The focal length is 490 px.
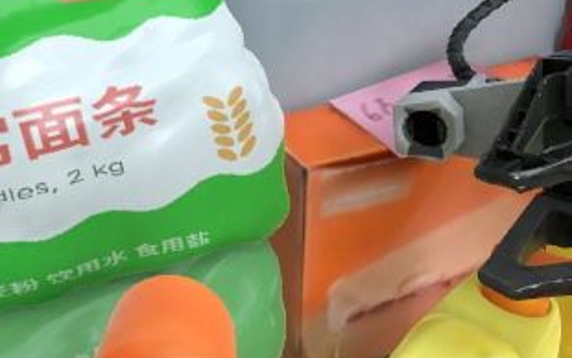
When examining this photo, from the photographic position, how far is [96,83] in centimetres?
25.5

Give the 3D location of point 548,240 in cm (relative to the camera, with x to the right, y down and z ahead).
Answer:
(10.4, 2.3, 23.8)

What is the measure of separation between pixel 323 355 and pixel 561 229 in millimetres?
291

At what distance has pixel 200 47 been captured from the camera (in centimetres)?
28.0

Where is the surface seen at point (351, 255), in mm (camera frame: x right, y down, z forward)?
(43, 57, 425)

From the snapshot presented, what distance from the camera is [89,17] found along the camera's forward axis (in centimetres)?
25.9

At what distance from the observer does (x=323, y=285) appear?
42.8cm

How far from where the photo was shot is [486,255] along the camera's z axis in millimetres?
517

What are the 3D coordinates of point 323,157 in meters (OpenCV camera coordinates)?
(0.020, -0.018, 0.367)

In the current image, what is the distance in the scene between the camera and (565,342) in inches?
20.31

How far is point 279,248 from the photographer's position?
439mm

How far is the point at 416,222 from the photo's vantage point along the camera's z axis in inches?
17.38

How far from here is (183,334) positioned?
101 mm

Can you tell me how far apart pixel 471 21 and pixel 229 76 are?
17.4 cm
